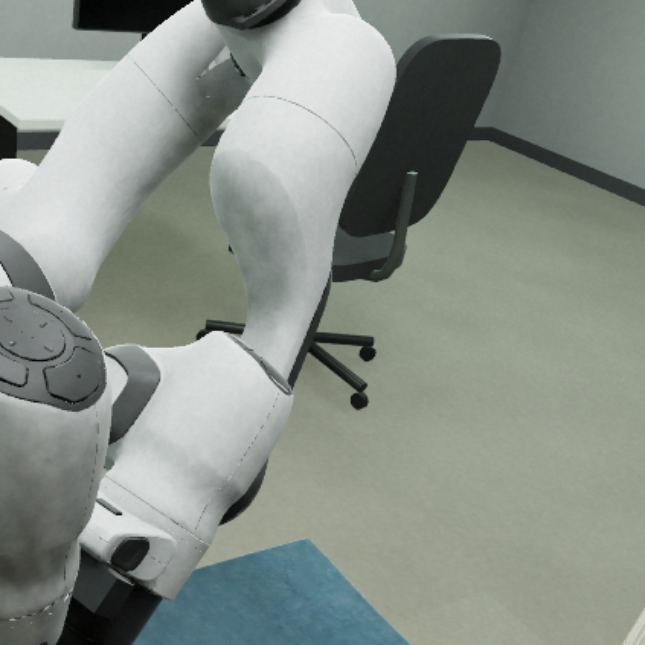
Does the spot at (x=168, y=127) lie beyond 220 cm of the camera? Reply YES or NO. NO.
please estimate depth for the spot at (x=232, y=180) About 73.1 cm.
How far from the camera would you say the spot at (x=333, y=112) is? About 73.8 cm.
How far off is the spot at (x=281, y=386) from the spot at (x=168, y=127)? About 36.9 cm.
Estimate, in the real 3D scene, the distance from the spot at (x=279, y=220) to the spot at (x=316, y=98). About 9.4 cm.
